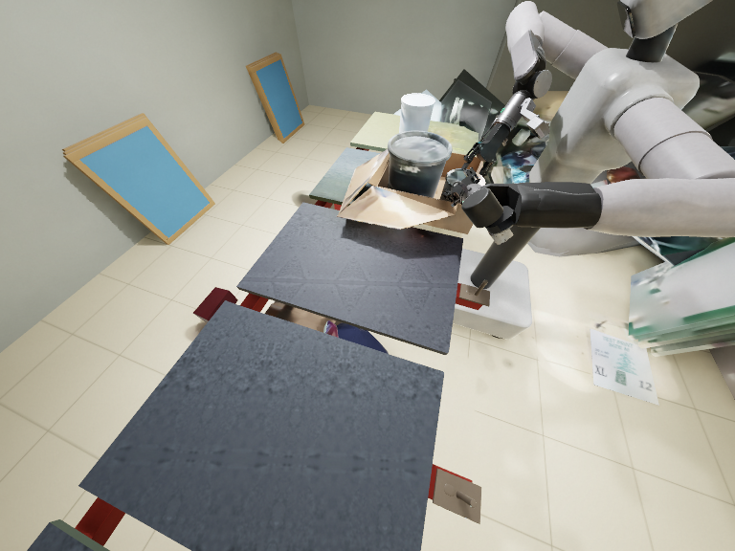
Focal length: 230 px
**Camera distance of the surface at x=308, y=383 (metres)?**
Around 0.514 m

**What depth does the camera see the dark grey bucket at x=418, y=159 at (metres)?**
Around 0.679 m

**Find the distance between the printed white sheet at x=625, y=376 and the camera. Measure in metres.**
Around 1.341 m

